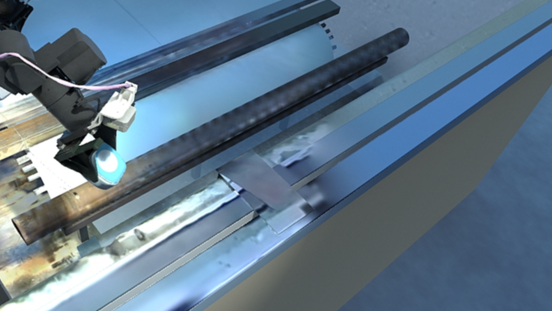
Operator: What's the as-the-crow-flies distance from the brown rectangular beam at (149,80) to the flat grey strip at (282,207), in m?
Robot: Approx. 0.9 m.
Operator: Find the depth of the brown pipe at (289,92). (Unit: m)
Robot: Approx. 1.7 m.
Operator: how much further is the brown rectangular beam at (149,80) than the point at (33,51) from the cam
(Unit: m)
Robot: Approx. 0.9 m.
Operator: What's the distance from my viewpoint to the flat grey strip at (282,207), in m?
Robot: Approx. 1.0 m.
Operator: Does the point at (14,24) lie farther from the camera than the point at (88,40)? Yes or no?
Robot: Yes.
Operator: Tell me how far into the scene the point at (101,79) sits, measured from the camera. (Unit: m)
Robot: Approx. 1.7 m.
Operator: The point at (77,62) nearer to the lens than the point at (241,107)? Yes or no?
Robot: Yes.
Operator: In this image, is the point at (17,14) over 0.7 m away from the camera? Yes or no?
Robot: Yes.
